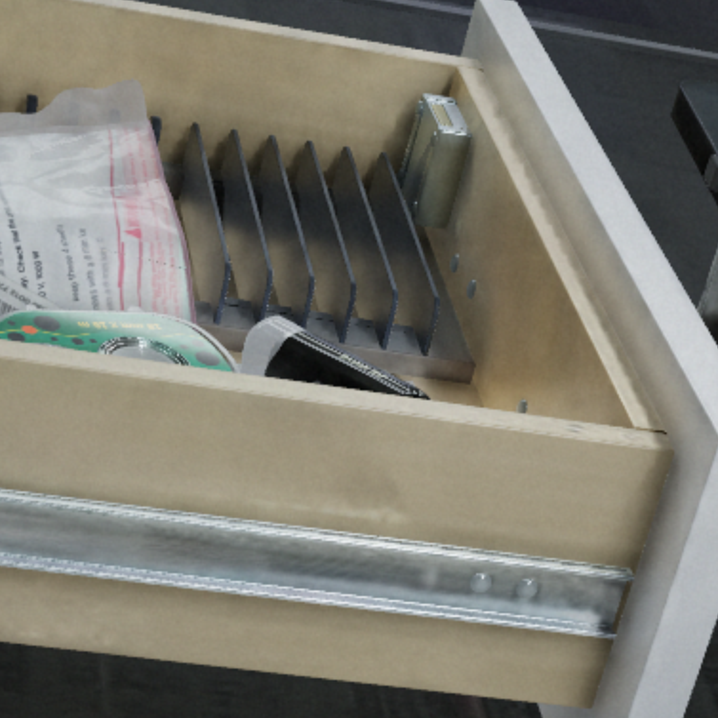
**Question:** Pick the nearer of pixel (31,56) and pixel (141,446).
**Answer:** pixel (141,446)

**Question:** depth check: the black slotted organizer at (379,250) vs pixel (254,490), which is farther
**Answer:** The black slotted organizer at (379,250).

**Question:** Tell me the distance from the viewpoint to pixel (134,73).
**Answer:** 109.5 centimeters, roughly.

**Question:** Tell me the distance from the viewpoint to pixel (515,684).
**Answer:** I'd say 85.8 centimeters.

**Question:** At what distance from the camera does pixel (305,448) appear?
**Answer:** It's 80.4 centimeters away.

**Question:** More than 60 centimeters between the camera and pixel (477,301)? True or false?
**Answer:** true

